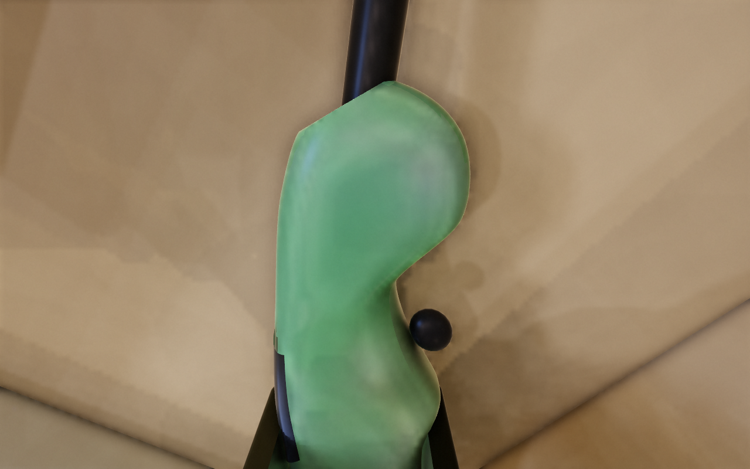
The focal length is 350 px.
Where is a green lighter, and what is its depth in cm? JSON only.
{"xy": [393, 193], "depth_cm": 6.3}
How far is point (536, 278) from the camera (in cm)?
11.4
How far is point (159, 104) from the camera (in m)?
0.090
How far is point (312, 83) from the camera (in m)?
0.087
